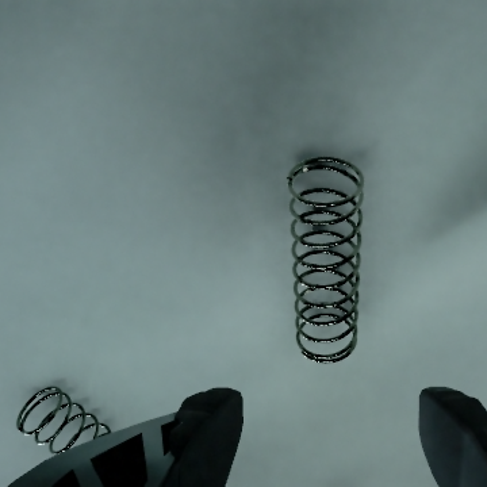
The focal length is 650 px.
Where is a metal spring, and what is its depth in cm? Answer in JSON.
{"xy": [315, 359], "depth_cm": 15.9}
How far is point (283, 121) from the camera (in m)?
0.131
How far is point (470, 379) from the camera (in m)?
0.187
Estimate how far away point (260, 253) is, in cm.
15.6
